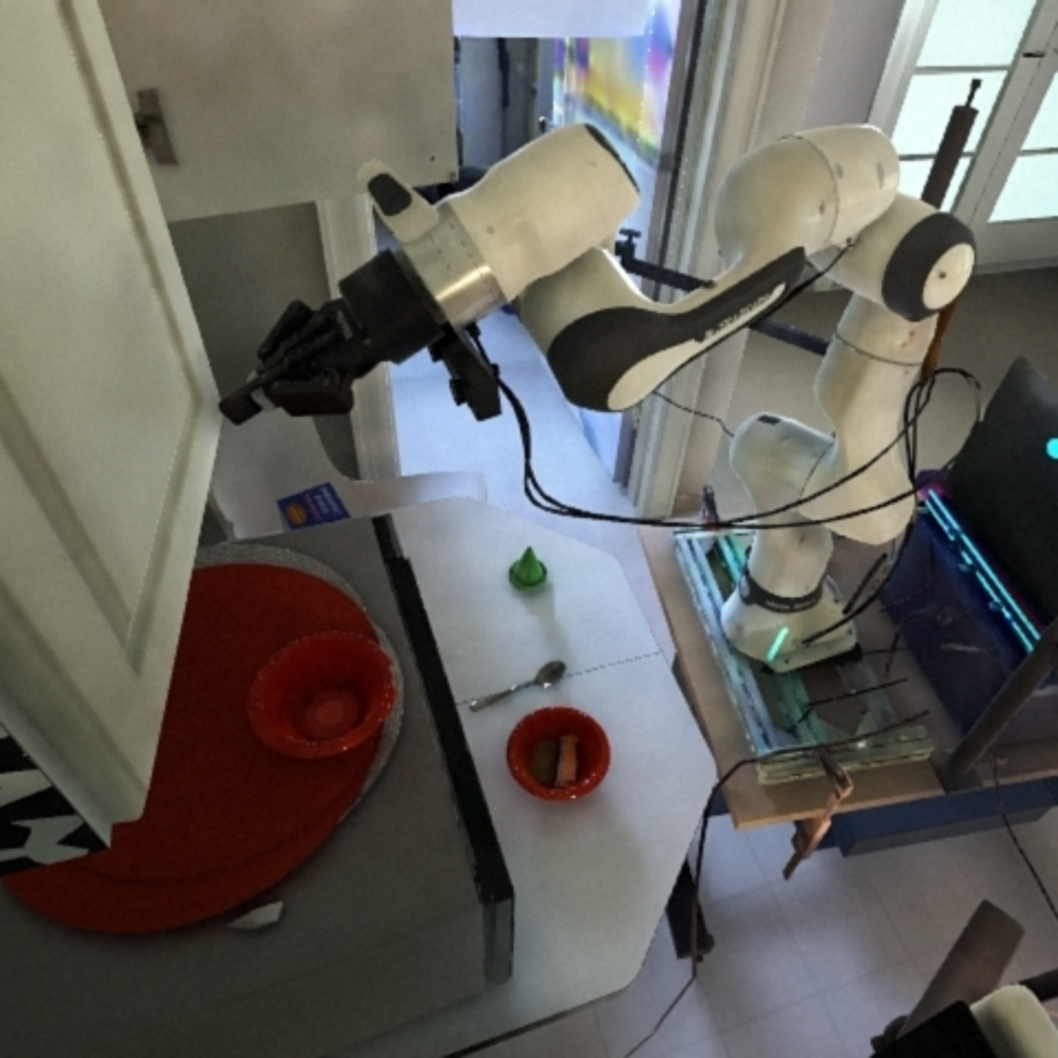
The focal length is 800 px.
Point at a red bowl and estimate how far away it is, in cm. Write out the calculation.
Location: (305, 677)
Opposite edges: (249, 695), (396, 695)
Apparent span = 396 - 249 = 147 px
Actual span ≈ 14.8 cm
Distance = focal length · actual span / apparent span = 800 · 14.8 / 147 = 80.5 cm
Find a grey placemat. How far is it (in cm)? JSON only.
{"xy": [384, 748], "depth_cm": 85.5}
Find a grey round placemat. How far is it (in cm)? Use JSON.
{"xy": [225, 556], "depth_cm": 101.4}
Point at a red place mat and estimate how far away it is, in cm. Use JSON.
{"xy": [76, 902], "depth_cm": 72.0}
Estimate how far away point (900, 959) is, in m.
1.73
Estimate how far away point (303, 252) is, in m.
1.63
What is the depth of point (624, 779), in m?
1.19
